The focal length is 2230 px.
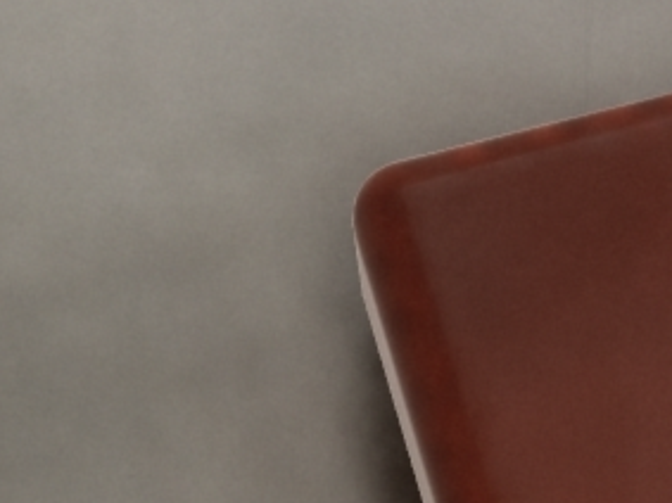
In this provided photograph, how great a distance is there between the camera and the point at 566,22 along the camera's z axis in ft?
1.165

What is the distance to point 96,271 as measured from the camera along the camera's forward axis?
33.9 cm

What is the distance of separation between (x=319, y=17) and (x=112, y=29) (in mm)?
34

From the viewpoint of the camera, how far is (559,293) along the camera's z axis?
29.2cm

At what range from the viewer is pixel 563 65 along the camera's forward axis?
35.1 centimetres

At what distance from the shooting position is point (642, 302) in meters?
0.290

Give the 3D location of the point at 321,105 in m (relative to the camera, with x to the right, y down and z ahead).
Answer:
(-0.002, -0.023, 0.351)

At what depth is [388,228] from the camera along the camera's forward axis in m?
0.300

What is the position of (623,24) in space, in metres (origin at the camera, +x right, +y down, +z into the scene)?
(0.046, -0.036, 0.354)

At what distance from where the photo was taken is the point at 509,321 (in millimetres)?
290

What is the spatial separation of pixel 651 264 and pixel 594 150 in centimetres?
1.9

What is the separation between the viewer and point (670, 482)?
278mm

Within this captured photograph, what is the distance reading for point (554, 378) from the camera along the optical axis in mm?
286

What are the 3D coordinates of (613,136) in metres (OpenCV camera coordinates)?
(0.038, -0.016, 0.303)
